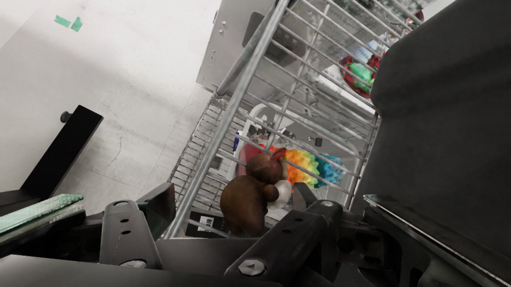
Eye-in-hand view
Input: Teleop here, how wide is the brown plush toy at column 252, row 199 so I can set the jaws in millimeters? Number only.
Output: 39
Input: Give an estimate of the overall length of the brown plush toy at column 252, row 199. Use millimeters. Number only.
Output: 72
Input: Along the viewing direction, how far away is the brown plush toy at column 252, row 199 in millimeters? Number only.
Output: 168
